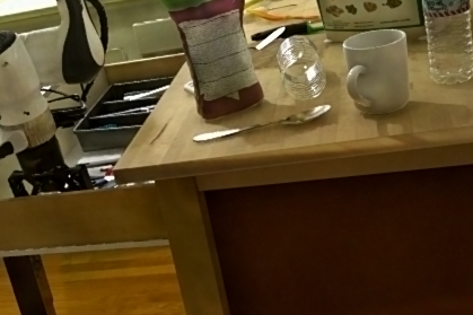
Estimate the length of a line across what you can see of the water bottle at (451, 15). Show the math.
Real size ~ 5.8 cm
Edge pixels: (424, 18), (469, 14)
Apparent size = sqrt((469 - 424)**2 + (18 - 14)**2) = 45 px
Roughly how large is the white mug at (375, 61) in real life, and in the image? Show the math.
Real size ~ 12.2 cm
Edge pixels: (373, 30), (380, 115)
Apparent size = sqrt((380 - 373)**2 + (115 - 30)**2) = 85 px
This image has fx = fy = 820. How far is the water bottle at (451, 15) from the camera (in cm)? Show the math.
Depth = focal length * real size / apparent size = 820 * 5.8 / 45 = 105.7 cm
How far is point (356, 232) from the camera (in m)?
1.212
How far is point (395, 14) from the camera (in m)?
1.363
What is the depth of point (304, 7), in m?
1.772
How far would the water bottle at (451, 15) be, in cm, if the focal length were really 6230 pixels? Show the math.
Depth = focal length * real size / apparent size = 6230 * 5.8 / 45 = 803.0 cm
